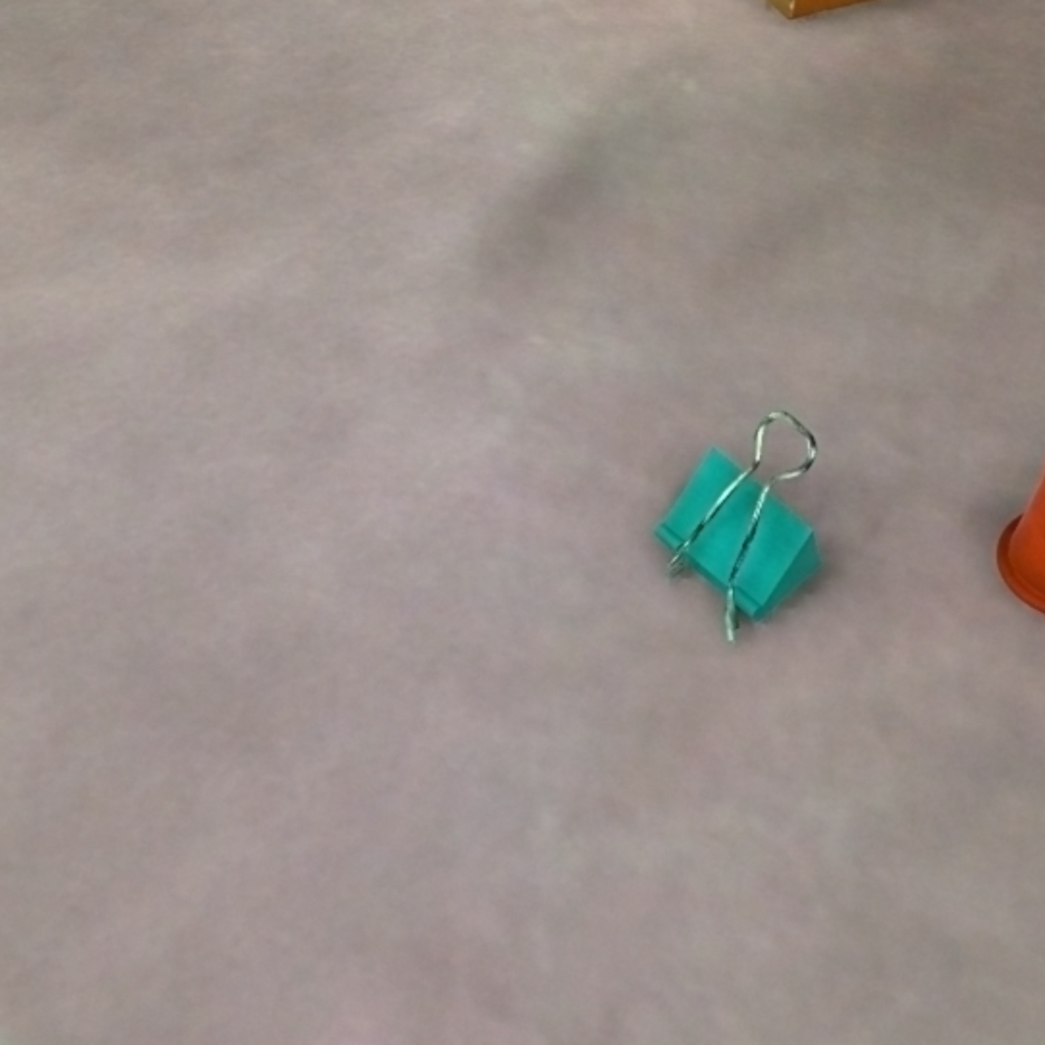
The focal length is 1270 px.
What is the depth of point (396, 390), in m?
0.305
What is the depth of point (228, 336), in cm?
31.7
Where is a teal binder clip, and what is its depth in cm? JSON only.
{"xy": [758, 535], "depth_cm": 26.2}
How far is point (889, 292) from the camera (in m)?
0.331
